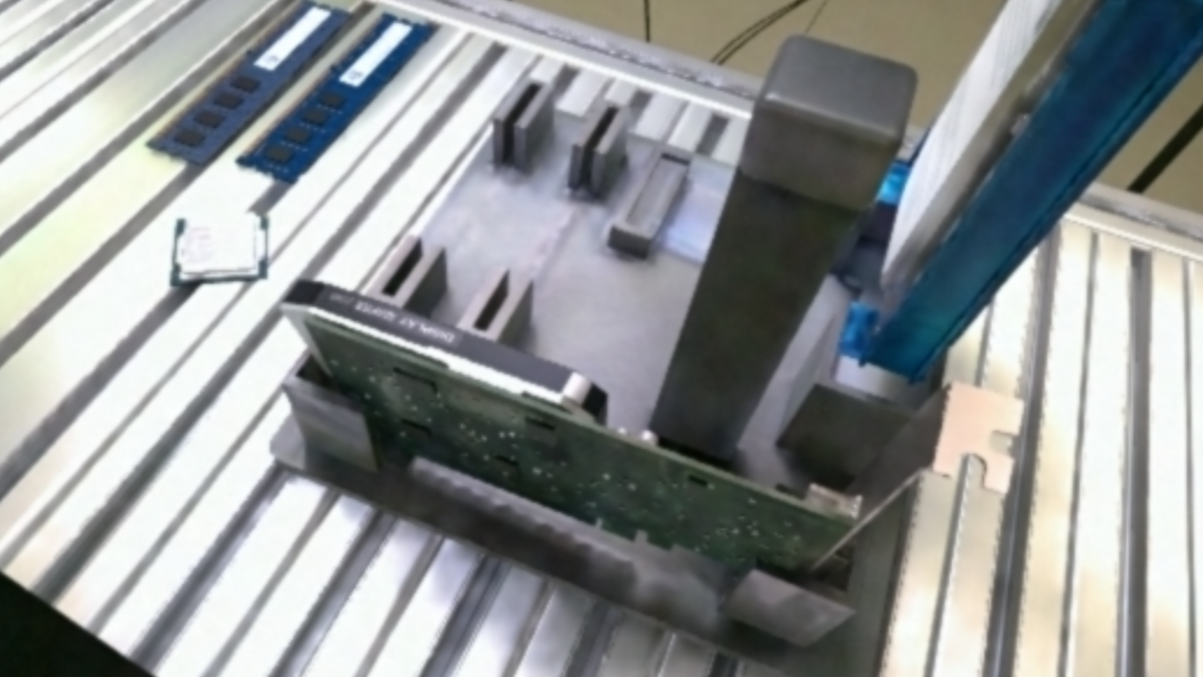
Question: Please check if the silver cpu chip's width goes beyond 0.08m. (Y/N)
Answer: N

